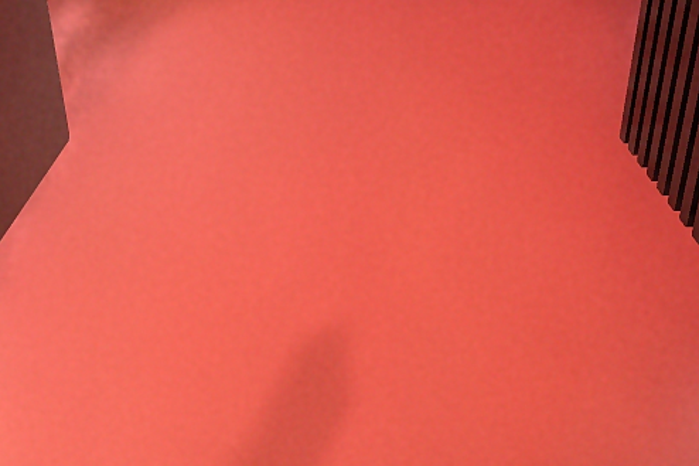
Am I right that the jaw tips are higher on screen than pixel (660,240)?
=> Yes.
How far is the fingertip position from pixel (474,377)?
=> Around 98 millimetres, I'd say.
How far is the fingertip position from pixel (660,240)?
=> Around 95 millimetres, I'd say.
